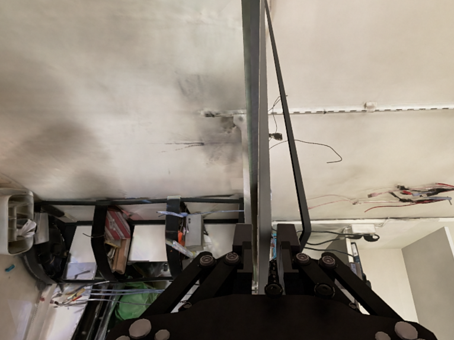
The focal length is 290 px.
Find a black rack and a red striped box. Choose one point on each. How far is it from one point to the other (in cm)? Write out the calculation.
Black rack: pixel (66, 231), depth: about 129.5 cm
Red striped box: pixel (111, 231), depth: about 109.1 cm
Offset in the image plane: about 30.1 cm
Depth offset = 129.5 - 109.1 = 20.4 cm
Straight-line distance = sqrt(offset in the image plane^2 + depth offset^2) = sqrt(30.1^2 + 20.4^2) = 36.4 cm
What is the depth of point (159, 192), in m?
1.060
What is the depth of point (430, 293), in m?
1.522
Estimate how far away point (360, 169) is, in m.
0.929
